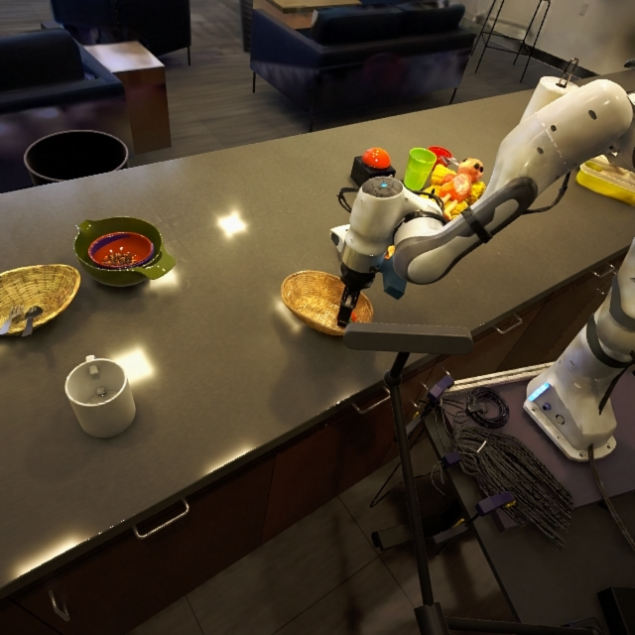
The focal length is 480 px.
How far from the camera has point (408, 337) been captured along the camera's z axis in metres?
0.650

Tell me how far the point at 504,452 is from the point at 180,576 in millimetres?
899

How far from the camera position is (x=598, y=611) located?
2.925 feet

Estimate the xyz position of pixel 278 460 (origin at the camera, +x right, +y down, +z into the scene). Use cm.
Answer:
(-9.0, 32.9, 109.9)

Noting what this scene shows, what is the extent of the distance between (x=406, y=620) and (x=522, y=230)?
1301 mm

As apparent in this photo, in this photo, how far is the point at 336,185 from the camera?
1.519 m

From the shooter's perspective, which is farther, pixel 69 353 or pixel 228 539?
pixel 228 539

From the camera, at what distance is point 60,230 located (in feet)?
3.940

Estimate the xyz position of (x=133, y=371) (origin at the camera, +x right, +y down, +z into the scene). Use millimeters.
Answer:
(-370, 109, 963)

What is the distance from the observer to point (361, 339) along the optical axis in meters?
0.662

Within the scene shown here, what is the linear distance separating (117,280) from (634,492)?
1.231 m

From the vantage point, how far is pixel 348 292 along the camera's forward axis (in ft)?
3.273

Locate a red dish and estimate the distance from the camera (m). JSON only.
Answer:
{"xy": [145, 246], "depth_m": 1.140}

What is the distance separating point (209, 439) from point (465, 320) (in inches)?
26.87

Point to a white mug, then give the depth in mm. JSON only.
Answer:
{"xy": [102, 384], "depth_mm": 892}

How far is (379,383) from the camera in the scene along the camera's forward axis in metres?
1.044

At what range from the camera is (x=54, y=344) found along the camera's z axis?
0.978 metres

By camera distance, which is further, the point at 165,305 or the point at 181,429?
the point at 165,305

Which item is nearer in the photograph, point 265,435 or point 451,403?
point 265,435
